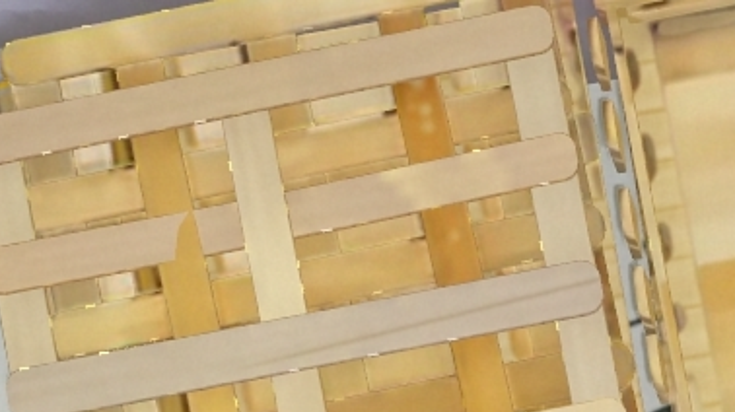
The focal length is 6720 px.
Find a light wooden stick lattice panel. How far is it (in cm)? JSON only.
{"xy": [8, 224], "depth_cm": 127.1}
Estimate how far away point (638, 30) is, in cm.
127.7
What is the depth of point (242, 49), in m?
1.284
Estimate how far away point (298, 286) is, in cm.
126.5
